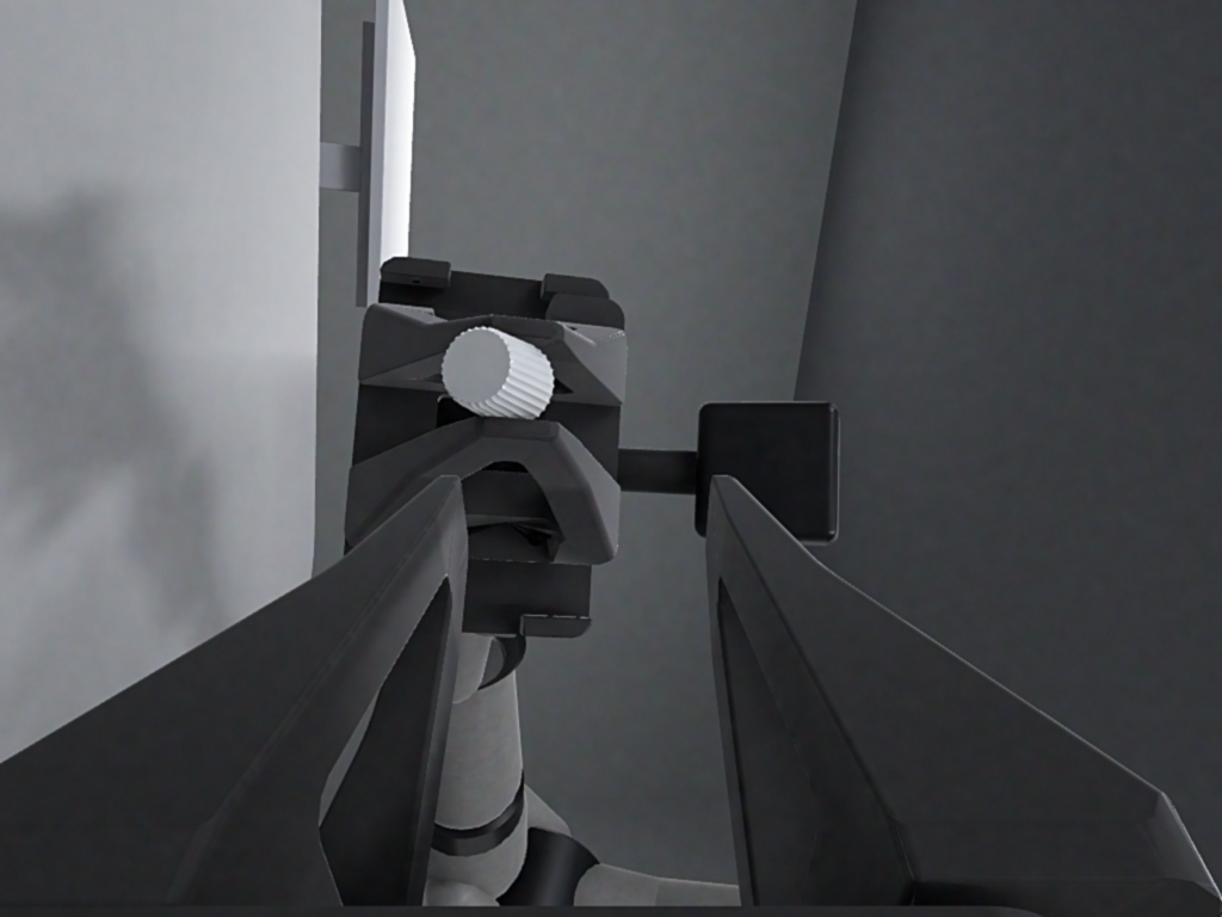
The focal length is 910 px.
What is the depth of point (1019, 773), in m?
0.060
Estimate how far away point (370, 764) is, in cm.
10.9
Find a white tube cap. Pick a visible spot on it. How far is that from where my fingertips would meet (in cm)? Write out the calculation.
Where the fingertips would meet: pixel (586, 510), depth ≈ 13.1 cm
White tube cap: pixel (516, 385), depth ≈ 15.6 cm
Ahead = object depth − fingertip depth = 15.6 − 13.1 = 2.5 cm
Right of the fingertips ≈ -1.3 cm
Down from the fingertips ≈ -2.0 cm
Distance = √(ahead² + right² + down²) = √(2.5² + (-1.3)² + (-2.0)²) = 3.5 cm
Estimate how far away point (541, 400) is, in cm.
16.5
